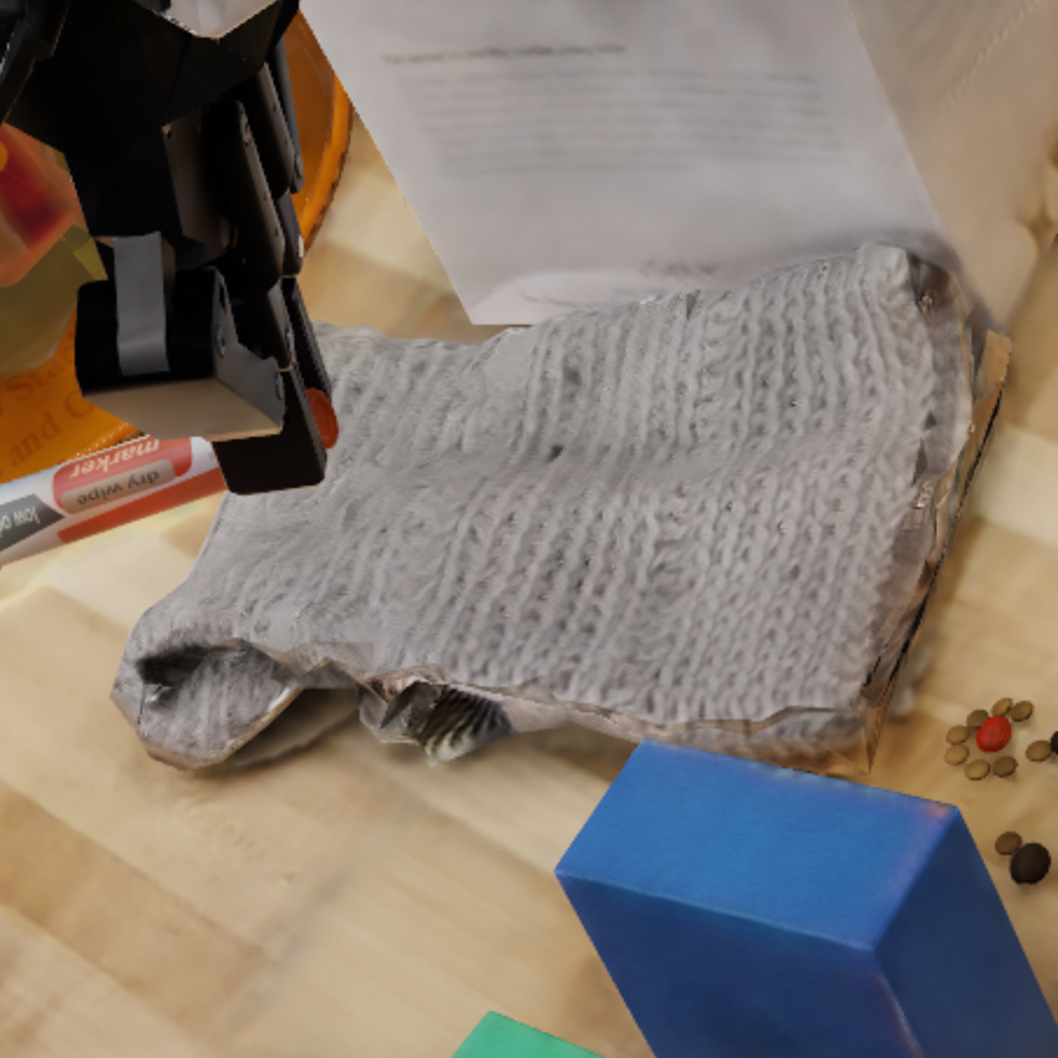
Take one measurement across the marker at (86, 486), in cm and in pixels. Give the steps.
Actual span ≈ 1.7 cm
Endpoints: (77, 457), (102, 532)
Span in the image = √((102 − 77)² + (532 − 457)²) = 79 px
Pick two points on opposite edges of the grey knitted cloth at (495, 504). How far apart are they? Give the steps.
Actual span ≈ 18.8 cm
Endpoints: (219, 503), (964, 508)
Span in the image = √((964 − 219)² + (508 − 503)²) = 745 px
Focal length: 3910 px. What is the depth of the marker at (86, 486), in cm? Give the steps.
Depth = focal length × actual span ÷ span in the image = 3910 × 1.7 ÷ 79 = 84.1 cm
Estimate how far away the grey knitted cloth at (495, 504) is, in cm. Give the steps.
Depth = focal length × actual span ÷ span in the image = 3910 × 18.8 ÷ 745 = 98.7 cm
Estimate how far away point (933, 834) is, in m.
0.735
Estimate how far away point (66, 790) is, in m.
0.967
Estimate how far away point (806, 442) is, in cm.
91.1
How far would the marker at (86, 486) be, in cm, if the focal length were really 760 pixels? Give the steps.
Depth = focal length × actual span ÷ span in the image = 760 × 1.7 ÷ 79 = 16.4 cm
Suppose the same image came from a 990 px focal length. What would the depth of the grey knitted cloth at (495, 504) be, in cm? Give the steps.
Depth = focal length × actual span ÷ span in the image = 990 × 18.8 ÷ 745 = 25.0 cm
